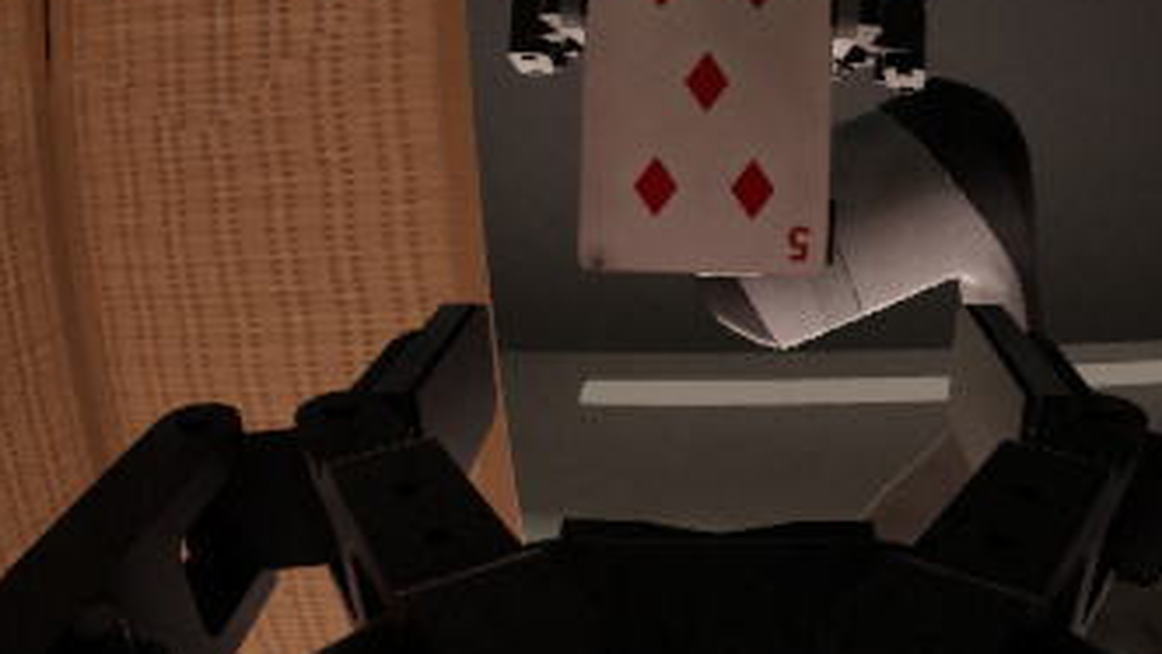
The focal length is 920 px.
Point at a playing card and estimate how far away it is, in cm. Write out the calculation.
Position in the image: (736, 61)
Opposite edges: (581, 83), (832, 90)
Apparent size = √((832 − 581)² + (90 − 83)²) = 251 px
Real size ≈ 5.7 cm
Distance from the camera = focal length × real size ÷ apparent size = 920 × 5.7 ÷ 251 = 20.9 cm
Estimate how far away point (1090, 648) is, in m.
0.07
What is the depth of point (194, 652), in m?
0.08
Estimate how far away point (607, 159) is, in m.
0.21
